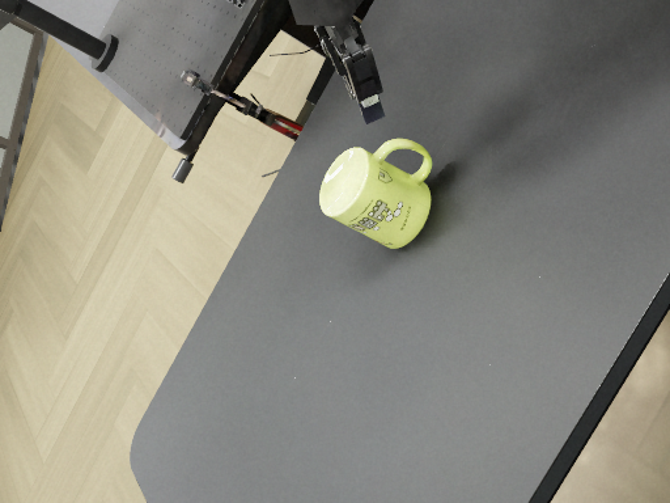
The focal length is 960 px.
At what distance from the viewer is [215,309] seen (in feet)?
4.54

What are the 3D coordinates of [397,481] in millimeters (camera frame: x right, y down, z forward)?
(62, 230, 958)

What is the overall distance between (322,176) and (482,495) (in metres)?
0.55

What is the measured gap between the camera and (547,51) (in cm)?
102.4

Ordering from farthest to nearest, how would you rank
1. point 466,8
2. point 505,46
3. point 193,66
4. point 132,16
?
point 132,16 → point 193,66 → point 466,8 → point 505,46

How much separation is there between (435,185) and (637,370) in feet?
2.63

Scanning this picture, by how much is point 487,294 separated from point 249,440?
1.303ft

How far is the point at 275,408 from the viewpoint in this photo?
117.2 cm

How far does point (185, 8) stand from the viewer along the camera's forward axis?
1.55m

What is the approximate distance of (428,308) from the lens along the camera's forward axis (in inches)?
40.12

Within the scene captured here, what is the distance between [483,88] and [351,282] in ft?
0.90

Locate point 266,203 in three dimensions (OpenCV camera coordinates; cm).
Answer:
(-9.9, -6.9, 138.3)

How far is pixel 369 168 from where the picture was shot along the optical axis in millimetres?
1032

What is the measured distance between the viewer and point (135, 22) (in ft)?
5.64

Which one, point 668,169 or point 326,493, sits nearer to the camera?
point 668,169

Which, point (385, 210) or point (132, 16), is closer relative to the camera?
point (385, 210)

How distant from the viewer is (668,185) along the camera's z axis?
0.83 m

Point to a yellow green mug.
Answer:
(393, 206)
